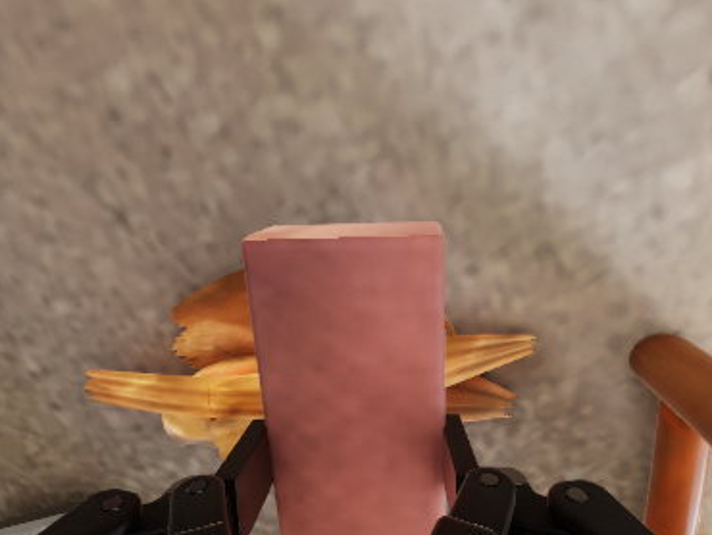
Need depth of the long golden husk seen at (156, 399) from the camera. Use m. 0.293 metres.
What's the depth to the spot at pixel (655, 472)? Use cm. 26.3 centimetres.
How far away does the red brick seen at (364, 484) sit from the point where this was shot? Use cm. 14.2 centimetres.
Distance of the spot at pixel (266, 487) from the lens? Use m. 0.139 metres.
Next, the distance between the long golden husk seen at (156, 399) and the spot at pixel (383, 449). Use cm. 21.3 centimetres.
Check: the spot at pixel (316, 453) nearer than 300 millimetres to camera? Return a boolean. True
